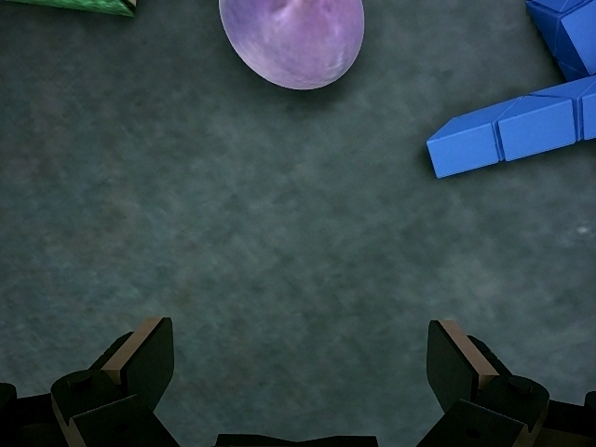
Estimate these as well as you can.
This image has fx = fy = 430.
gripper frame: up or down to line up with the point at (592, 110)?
For pointing at the point at (592, 110), the required vertical shift in the end effector's frame is up.
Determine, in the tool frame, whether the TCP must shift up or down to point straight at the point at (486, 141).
For pointing at the point at (486, 141), the required vertical shift in gripper coordinates is up.
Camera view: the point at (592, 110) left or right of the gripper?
Horizontally, the point at (592, 110) is offset from the gripper to the right.
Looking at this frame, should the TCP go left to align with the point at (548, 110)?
no
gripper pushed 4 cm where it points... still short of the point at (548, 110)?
yes
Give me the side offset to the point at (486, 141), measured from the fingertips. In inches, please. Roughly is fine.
The left/right displacement of the point at (486, 141) relative to the tool tip is 4 in right.
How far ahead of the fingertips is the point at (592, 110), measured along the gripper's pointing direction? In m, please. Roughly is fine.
For the fingertips to be even with the point at (592, 110), the arm must advance 0.06 m.
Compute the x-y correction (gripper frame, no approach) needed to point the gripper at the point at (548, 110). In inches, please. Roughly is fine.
Aligning the claw with the point at (548, 110) in the gripper frame takes 4 in right and 3 in up.
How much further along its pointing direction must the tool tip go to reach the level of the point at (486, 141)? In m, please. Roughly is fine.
Counting only the direction the gripper points, the point at (486, 141) is ahead of the jaw tips by 0.08 m.
